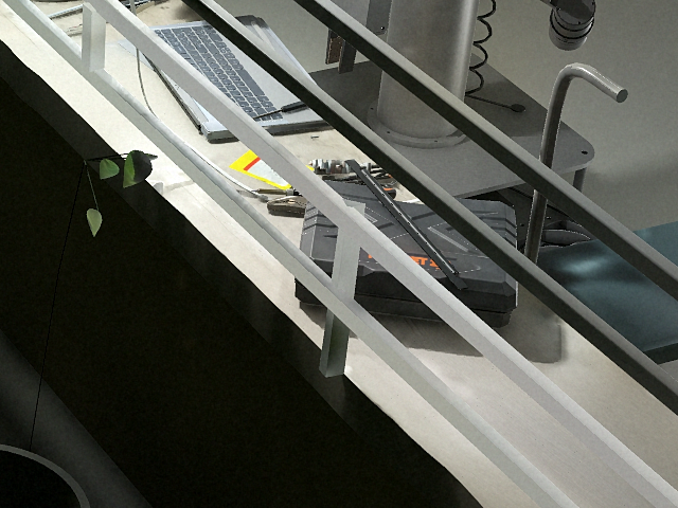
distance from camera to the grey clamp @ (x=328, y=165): 3.25 m
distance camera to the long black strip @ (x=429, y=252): 3.01 m
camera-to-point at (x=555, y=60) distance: 4.90 m
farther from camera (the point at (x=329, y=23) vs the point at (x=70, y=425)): the point at (x=70, y=425)
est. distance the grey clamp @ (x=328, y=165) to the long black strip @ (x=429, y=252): 0.31 m
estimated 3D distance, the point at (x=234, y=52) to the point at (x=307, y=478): 0.85 m
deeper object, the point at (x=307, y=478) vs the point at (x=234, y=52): the point at (x=234, y=52)
